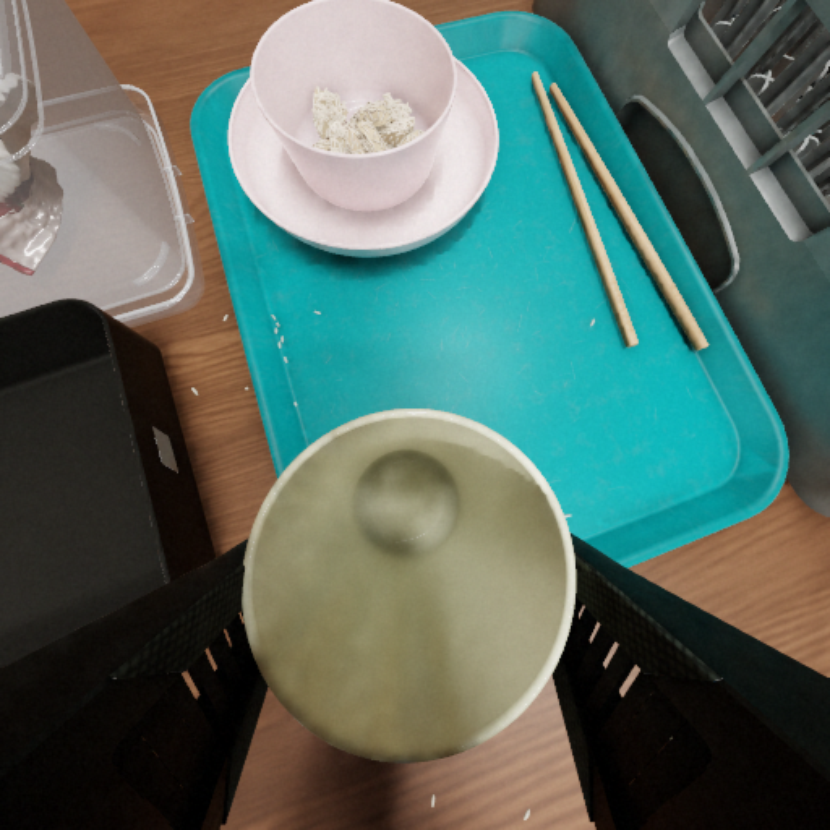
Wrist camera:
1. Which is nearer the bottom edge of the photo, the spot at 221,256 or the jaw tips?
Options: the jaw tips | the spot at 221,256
the jaw tips
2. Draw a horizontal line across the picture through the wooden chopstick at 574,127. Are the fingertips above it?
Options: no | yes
no
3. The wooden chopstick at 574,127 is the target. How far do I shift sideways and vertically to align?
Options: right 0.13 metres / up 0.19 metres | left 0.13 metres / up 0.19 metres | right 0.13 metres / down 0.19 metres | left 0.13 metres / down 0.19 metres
right 0.13 metres / up 0.19 metres
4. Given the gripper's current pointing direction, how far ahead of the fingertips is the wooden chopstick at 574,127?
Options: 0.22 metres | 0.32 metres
0.22 metres
